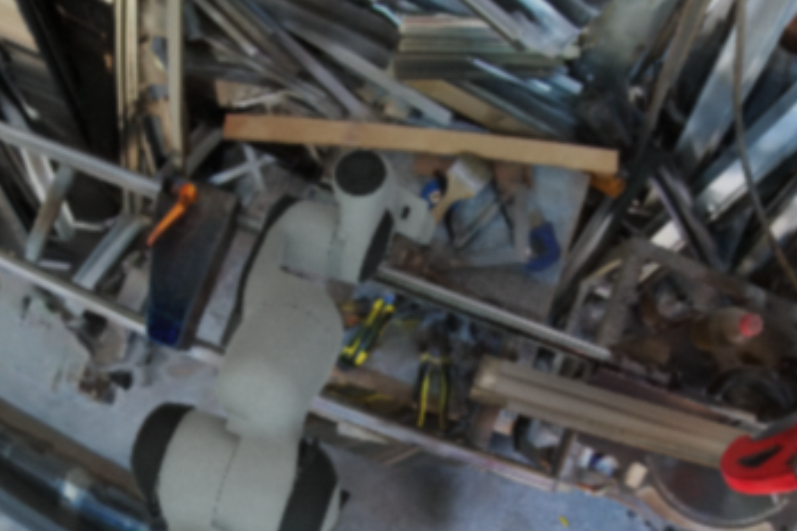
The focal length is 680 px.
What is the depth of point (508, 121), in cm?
122.9
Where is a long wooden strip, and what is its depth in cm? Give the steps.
Position in the image: (547, 149)
Opposite edges: (225, 124), (616, 158)
Span in pixels = sqrt((616 - 225)^2 + (158 - 124)^2) = 392 px
Real span: about 74.0 cm
Depth = focal length * real span / span in pixels = 680 * 74.0 / 392 = 128.4 cm
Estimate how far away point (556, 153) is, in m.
1.219
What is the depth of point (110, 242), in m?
1.401
